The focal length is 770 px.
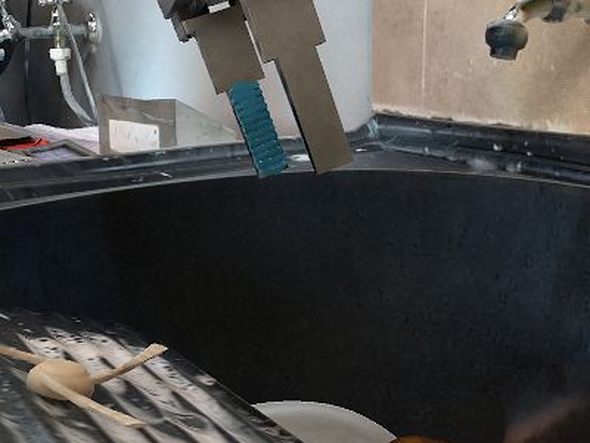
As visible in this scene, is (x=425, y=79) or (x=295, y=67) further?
(x=425, y=79)

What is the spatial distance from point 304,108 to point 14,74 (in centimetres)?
160.4

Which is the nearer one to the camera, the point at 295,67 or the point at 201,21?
the point at 295,67

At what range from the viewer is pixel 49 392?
0.34 meters

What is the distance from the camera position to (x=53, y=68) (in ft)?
4.99

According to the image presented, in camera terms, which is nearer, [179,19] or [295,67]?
[295,67]

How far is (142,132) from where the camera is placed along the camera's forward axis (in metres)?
0.75

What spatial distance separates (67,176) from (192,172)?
0.09 metres

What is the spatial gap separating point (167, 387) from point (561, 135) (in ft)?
1.06

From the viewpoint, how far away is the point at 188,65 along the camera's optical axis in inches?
41.03

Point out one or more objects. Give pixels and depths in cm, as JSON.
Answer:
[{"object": "cream robot side brush", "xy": [71, 383], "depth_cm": 34.8}]

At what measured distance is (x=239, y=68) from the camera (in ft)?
1.33

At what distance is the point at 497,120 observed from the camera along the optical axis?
0.60 metres

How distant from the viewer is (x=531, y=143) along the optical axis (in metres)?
0.56

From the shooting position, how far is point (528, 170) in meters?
0.56

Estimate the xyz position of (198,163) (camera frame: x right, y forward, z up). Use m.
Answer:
(-0.075, 0.604, 0.046)

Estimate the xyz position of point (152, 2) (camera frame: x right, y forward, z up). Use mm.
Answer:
(-204, 1103, 315)

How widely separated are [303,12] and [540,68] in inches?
12.32
